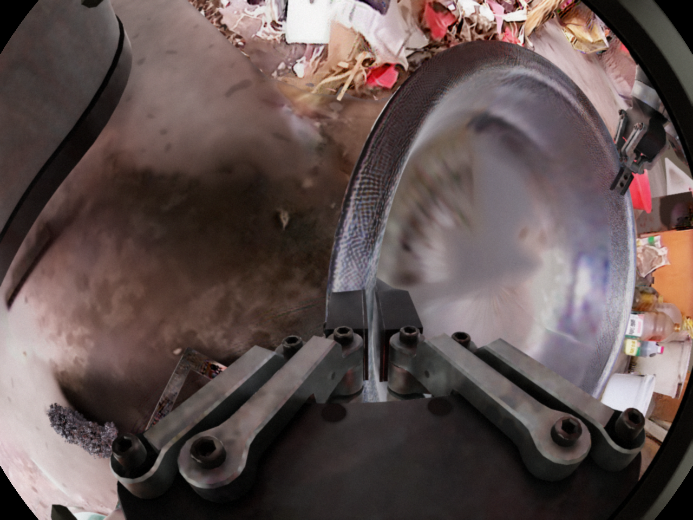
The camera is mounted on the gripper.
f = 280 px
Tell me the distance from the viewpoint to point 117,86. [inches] 8.0 inches.
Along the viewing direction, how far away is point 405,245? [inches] 8.6 inches.
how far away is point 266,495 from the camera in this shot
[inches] 1.1 inches.
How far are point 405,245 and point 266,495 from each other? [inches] 8.0 inches.
